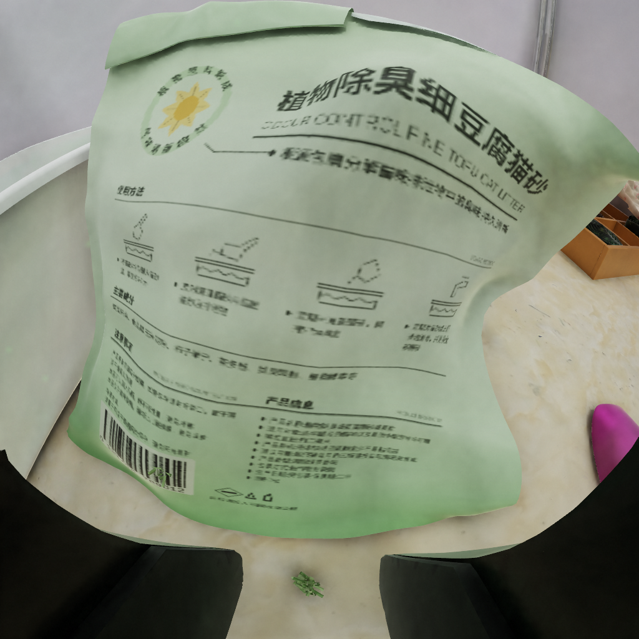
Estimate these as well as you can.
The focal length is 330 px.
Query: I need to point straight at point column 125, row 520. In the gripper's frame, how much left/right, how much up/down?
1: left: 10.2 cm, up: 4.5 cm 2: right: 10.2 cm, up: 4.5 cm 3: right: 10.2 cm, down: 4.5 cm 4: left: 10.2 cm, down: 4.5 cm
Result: 4
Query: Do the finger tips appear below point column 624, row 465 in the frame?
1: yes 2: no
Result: 1
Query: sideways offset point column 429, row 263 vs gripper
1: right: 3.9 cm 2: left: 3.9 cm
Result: 1
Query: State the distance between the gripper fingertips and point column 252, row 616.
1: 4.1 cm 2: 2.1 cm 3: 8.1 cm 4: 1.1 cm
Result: 3
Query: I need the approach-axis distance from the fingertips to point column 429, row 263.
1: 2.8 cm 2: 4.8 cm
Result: 1
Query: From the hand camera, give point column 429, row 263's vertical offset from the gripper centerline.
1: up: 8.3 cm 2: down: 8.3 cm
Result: 1
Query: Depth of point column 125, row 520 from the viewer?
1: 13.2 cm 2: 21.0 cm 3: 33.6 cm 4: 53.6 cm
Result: 1
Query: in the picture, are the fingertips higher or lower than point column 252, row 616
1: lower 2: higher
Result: 2
